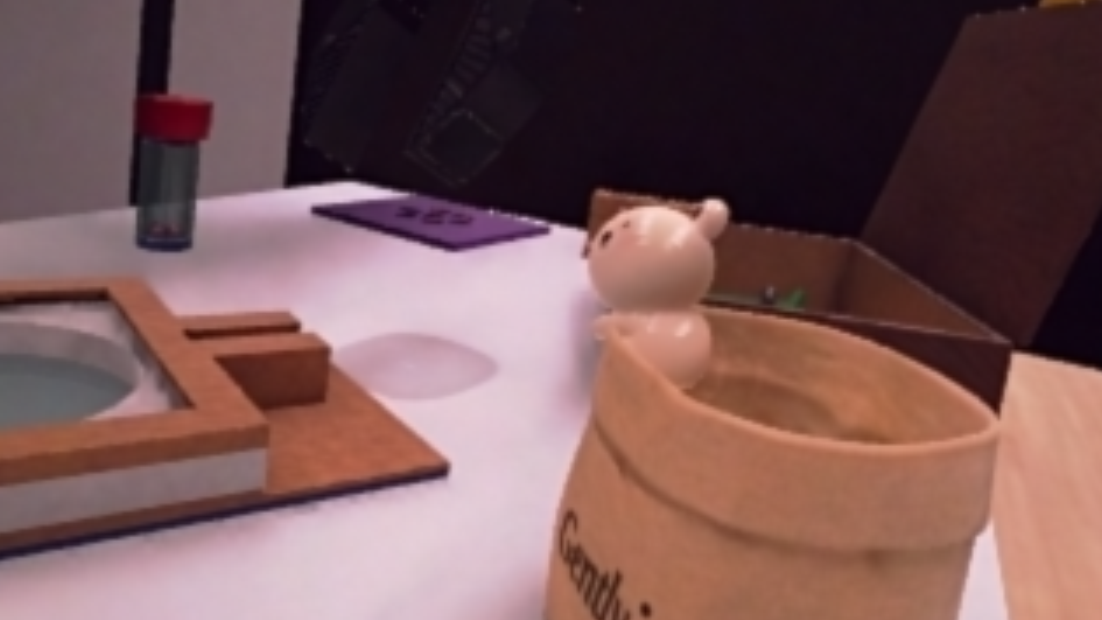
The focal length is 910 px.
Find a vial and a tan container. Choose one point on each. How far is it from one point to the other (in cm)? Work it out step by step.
Vial: at (180, 173), depth ≈ 48.7 cm
Tan container: at (806, 457), depth ≈ 14.4 cm
Difference across the image ≈ 22.6 cm
Depth difference = 48.7 − 14.4 = 34.3 cm
Distance = √(difference across the image² + depth difference²) = √(22.6² + 34.3²) = 41.1 cm
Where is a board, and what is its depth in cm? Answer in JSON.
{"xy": [358, 211], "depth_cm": 64.2}
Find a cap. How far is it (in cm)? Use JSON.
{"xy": [180, 113], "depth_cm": 47.6}
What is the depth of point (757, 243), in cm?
51.1
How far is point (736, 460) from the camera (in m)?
0.15
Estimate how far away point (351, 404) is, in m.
0.31
